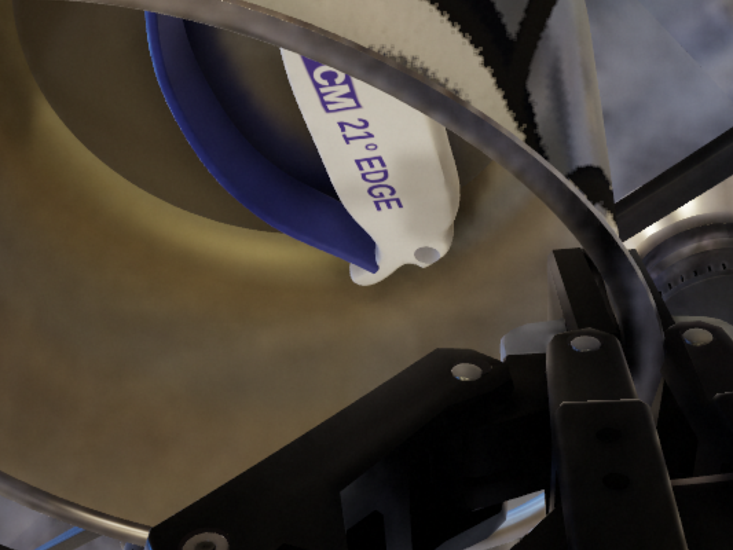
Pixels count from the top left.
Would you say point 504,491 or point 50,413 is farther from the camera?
point 50,413
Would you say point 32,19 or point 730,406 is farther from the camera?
point 32,19
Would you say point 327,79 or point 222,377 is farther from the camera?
point 222,377
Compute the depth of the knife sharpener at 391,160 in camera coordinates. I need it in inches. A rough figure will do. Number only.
8
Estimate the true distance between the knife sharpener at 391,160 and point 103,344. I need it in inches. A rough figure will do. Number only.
4
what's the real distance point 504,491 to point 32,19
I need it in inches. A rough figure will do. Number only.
7
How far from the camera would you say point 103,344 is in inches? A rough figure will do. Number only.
9
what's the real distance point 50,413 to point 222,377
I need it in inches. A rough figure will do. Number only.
2
